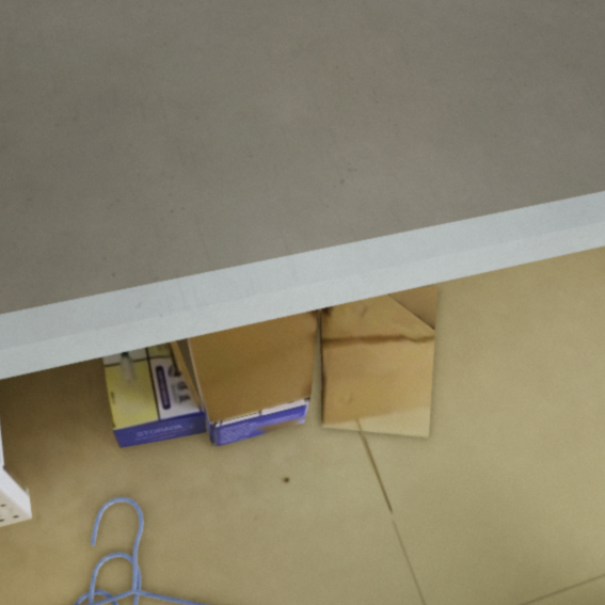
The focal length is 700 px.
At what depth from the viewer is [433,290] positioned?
45.12 inches

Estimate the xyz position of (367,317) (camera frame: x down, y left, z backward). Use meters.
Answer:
(0.024, -0.103, -1.112)

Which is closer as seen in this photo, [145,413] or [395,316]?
[145,413]

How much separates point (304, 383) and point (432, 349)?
10.09 inches

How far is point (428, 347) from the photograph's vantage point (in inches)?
43.08

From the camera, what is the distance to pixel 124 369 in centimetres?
95.1

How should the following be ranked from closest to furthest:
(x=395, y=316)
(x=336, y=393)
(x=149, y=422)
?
1. (x=149, y=422)
2. (x=336, y=393)
3. (x=395, y=316)

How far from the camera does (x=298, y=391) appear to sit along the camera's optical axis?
36.60 inches

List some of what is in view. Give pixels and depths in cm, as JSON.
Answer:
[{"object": "blue hanger", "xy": [110, 502], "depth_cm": 92.4}]

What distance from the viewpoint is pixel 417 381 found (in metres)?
1.064

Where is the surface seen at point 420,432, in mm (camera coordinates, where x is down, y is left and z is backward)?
(190, -173, -1024)

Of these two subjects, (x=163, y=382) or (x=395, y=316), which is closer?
(x=163, y=382)

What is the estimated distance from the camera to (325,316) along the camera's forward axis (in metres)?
1.106

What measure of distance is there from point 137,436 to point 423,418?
41.2 cm

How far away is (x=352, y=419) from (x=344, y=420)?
0.013 meters

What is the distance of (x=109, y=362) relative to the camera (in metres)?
0.955

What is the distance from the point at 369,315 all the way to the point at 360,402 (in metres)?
0.150

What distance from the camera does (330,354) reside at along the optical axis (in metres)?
1.074
